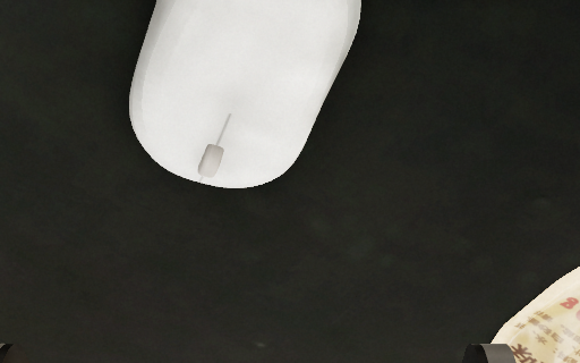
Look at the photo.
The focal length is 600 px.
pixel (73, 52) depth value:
20.6 centimetres
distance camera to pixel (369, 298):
29.3 centimetres
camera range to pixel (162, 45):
17.5 centimetres
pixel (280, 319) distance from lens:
30.3 centimetres
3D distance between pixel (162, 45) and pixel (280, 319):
17.1 centimetres
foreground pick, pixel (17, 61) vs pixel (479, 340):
Pixel (17, 61)
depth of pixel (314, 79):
18.0 centimetres
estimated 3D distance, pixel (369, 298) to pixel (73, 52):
17.5 centimetres
